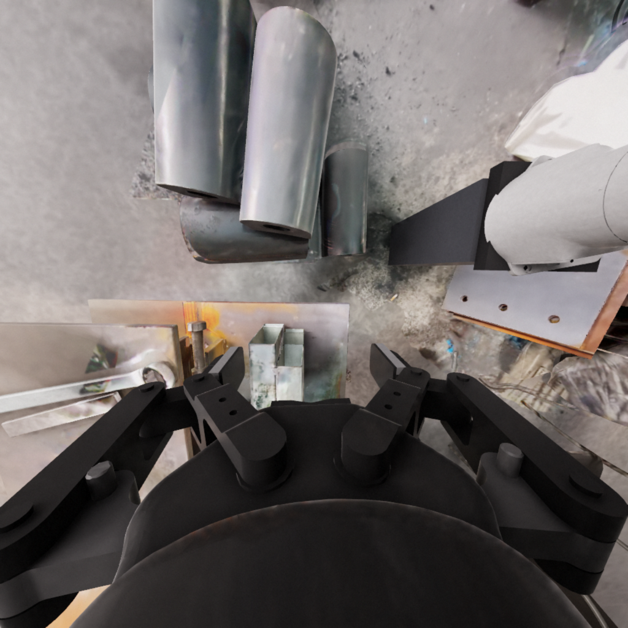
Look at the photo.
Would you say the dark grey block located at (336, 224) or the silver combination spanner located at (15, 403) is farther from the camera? the dark grey block
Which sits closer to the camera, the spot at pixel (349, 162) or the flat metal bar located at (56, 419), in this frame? the flat metal bar located at (56, 419)
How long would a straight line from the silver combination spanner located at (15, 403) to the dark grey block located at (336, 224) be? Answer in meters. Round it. 0.70 m
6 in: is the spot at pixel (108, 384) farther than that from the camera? yes
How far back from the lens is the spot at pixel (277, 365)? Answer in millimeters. 314 mm
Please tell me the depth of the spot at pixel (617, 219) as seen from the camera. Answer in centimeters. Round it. 22 cm
